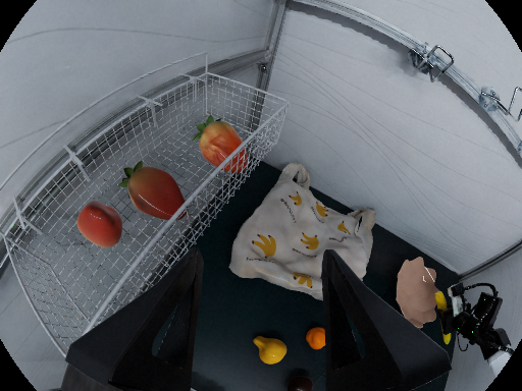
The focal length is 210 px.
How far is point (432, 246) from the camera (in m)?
0.627
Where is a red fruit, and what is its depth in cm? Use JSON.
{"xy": [161, 191], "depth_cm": 19.6}
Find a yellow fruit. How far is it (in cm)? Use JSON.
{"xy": [270, 347], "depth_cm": 36.0}
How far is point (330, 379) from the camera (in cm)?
6.5
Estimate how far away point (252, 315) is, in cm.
44.9
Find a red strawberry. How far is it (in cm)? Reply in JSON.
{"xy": [218, 147], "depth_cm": 23.8}
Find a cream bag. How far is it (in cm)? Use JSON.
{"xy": [294, 228], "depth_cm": 54.5}
